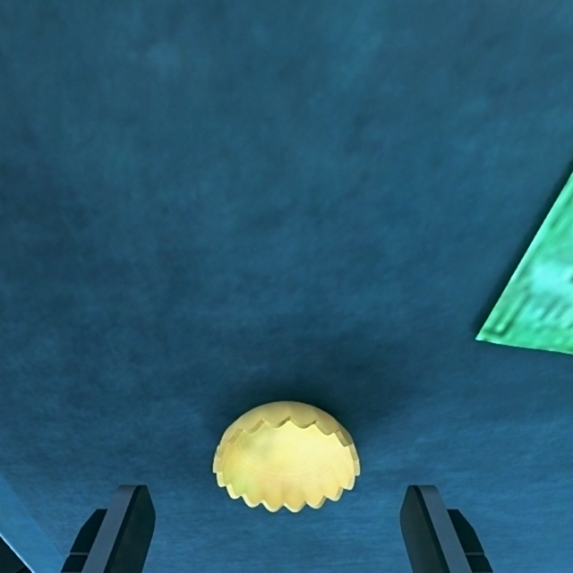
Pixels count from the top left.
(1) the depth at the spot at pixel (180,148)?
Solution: approx. 8.2 cm
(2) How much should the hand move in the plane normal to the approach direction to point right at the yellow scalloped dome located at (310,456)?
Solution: right by 1.2 cm, down by 1.1 cm
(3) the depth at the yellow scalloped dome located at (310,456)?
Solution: approx. 12.8 cm
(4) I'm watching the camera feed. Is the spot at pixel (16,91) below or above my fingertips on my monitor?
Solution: above
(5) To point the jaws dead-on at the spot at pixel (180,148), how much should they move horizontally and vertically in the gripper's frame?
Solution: left by 2.3 cm, up by 9.6 cm
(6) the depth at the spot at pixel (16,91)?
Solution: approx. 7.6 cm
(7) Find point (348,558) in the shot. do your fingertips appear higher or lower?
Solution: higher
